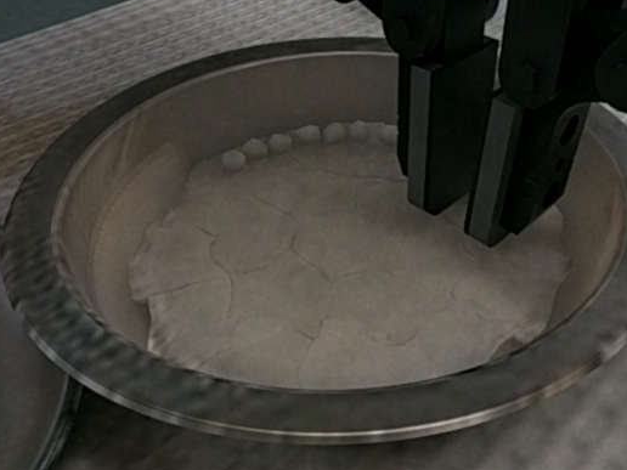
<question>Is point (112, 131) more in the foreground than point (180, 330)? (yes/no)</question>
<answer>no</answer>
<question>In this photo, does point (134, 423) lie less than 7.8 centimetres from the point the shot was taken from? (yes/no)</question>
<answer>no</answer>
<question>Guess how far point (34, 303) is from the lens. Give it in cm. Tell me briefly.</question>
<answer>Roughly 11.6 centimetres from the viewpoint.</answer>
<question>Roughly how far is point (592, 313) from point (34, 303) in the actual scene (cm)? Tell me briefly.</question>
<answer>Roughly 9.5 centimetres in a straight line.</answer>
<question>What's the distance to point (57, 367) from the camera position (cm)? Tell me briefly.</question>
<answer>14.3 centimetres or so.</answer>
<question>Find the depth of point (467, 311). Give it in cm. Tell me briefly.</question>
<answer>Maybe 13.3 centimetres.</answer>
<question>What is the direct line distance between point (180, 330) and point (112, 131) (cm)? Tell me briefly.</question>
<answer>About 5.4 centimetres, straight-line.</answer>
